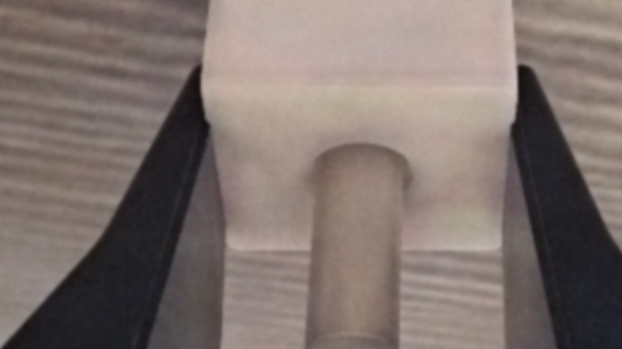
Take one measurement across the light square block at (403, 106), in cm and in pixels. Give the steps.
Physical size ~ 2.9 cm
Endpoints: (205, 106), (515, 106)
Apparent size = 515 - 205 = 310 px
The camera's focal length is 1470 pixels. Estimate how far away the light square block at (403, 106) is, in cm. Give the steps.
Depth = focal length * physical size / apparent size = 1470 * 2.9 / 310 = 13.8 cm
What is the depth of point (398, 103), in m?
0.138
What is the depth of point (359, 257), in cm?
13.5
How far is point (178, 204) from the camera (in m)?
0.130
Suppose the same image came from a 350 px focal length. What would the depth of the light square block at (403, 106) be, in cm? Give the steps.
Depth = focal length * physical size / apparent size = 350 * 2.9 / 310 = 3.3 cm
